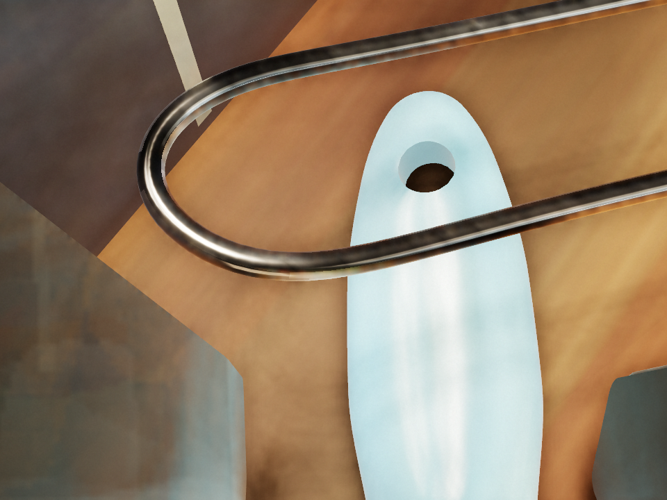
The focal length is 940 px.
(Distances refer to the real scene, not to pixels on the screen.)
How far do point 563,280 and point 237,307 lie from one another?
35 mm

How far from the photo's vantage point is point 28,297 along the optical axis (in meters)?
0.021

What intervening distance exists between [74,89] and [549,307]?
0.053 metres

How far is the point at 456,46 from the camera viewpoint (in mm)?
73

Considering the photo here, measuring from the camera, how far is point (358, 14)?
0.370 feet

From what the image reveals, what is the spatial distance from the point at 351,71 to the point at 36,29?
4.6 centimetres

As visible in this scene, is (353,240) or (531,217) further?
(353,240)

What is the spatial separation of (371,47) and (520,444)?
3.7 centimetres

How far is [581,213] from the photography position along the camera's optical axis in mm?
68

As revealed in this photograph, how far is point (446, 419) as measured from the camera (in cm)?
8.4

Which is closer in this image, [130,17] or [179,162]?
[130,17]

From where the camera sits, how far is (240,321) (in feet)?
0.326

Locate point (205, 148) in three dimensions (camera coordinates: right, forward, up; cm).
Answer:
(-1.5, 10.7, 1.2)

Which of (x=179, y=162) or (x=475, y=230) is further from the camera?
(x=179, y=162)

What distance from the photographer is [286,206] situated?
0.341ft

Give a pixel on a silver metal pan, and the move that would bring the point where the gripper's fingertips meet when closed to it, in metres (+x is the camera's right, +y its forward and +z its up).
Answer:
[409,247], offset (-0.002, -0.015, 0.015)

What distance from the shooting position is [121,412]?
3.0 cm

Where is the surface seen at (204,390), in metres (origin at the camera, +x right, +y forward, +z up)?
(-0.007, 0.048, -0.007)
